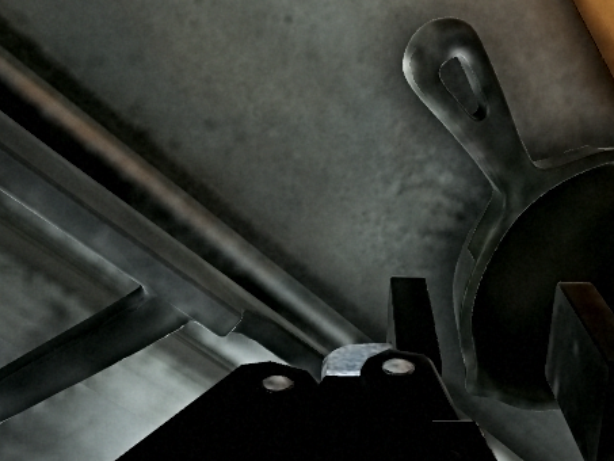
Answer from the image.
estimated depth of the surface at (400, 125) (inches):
9.5
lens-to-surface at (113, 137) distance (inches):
8.4
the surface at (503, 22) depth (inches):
9.4
